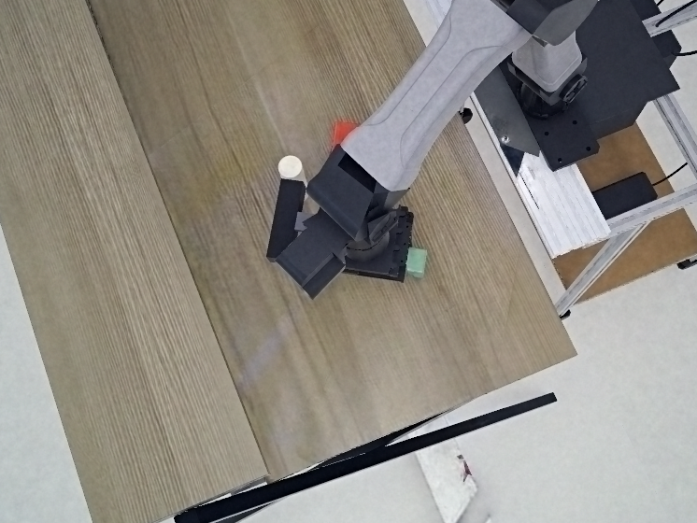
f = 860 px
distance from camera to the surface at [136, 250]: 95.7 cm
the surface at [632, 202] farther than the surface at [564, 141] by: 50.9 cm
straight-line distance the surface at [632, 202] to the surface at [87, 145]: 104.6 cm
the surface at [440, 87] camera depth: 73.0 cm
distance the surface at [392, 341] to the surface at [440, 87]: 40.6 cm
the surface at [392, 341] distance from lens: 105.2 cm
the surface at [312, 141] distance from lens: 112.8 cm
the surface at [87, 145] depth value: 99.4 cm
